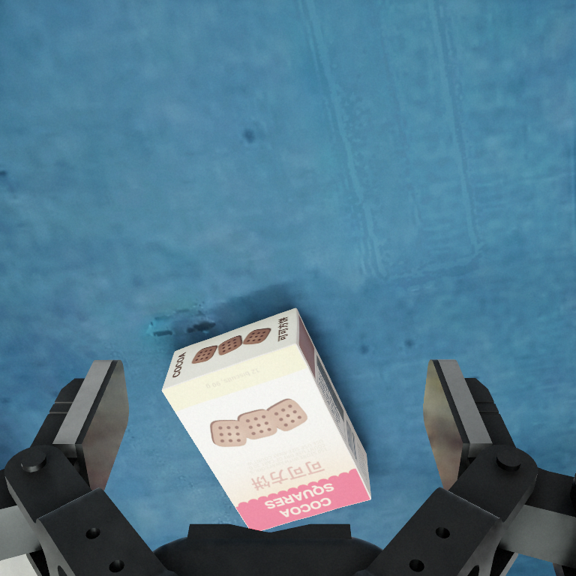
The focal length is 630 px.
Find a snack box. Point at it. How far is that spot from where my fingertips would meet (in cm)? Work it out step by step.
Where the fingertips would meet: at (276, 373), depth ≈ 18.4 cm
Snack box: at (238, 416), depth ≈ 43.6 cm
Ahead = object depth - fingertip depth = 43.6 - 18.4 = 25.2 cm
Right of the fingertips ≈ -3.1 cm
Down from the fingertips ≈ 6.4 cm
Straight-line distance = sqrt(ahead^2 + right^2 + down^2) = sqrt(25.2^2 + (-3.1)^2 + 6.4^2) = 26.2 cm
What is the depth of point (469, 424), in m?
0.146
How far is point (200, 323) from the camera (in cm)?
45.9
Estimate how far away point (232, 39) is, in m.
0.368
